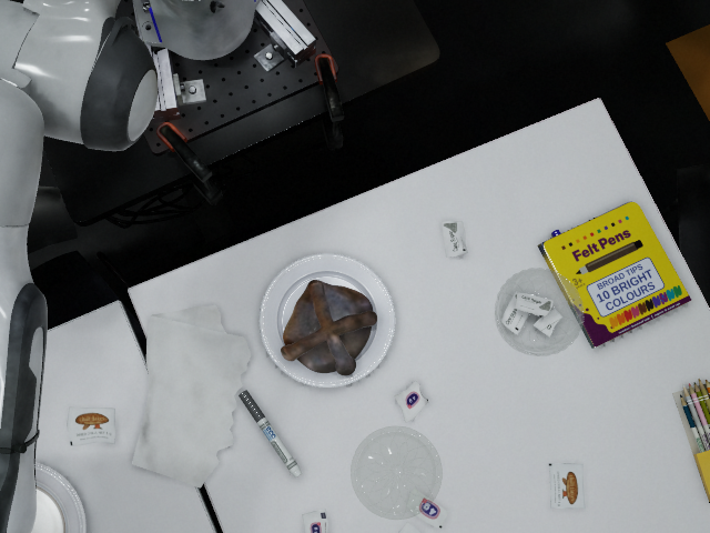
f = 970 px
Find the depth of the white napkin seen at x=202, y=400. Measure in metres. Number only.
1.33

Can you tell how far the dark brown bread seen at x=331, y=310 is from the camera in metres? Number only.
1.34

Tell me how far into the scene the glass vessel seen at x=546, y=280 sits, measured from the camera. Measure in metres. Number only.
1.36

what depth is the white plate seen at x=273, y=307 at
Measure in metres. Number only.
1.36

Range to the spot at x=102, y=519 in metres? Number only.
1.29

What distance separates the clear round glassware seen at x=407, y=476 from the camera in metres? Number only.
1.29

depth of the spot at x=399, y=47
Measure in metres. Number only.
1.47

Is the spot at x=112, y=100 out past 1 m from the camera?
No.

